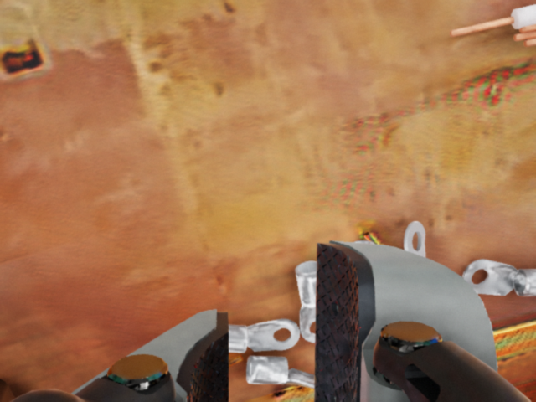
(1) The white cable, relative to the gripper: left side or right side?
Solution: right
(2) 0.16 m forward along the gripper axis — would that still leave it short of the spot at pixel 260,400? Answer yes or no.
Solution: no
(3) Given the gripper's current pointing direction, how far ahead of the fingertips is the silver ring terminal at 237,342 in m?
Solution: about 0.055 m
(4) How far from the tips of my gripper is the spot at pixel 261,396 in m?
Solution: about 0.092 m
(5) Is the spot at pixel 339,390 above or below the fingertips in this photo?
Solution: below
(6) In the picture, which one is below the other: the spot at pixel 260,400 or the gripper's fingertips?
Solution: the spot at pixel 260,400
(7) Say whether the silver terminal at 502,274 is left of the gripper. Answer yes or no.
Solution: no
